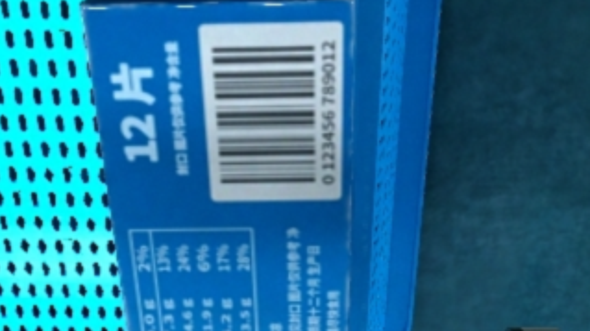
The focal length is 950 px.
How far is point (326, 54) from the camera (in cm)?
16.8
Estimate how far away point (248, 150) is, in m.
0.178
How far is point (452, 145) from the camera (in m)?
0.504
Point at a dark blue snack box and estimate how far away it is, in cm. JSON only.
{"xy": [256, 187], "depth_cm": 18.2}
